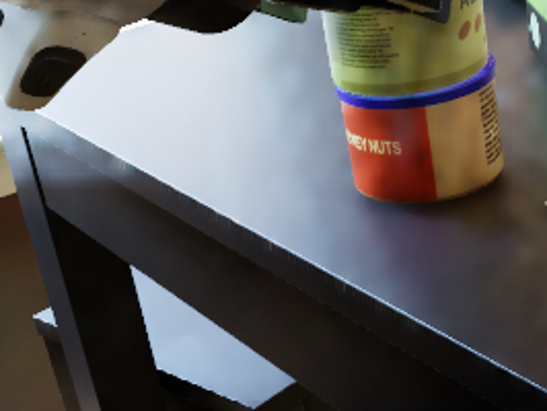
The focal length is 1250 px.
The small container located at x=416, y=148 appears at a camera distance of 64.9 cm.
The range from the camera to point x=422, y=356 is 55.8 cm.
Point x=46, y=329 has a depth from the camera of 132.4 cm.
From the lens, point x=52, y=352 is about 134.3 cm away.
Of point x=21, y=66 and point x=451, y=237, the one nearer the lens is point x=21, y=66.
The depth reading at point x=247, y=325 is 75.8 cm.
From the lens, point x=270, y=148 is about 78.2 cm away.
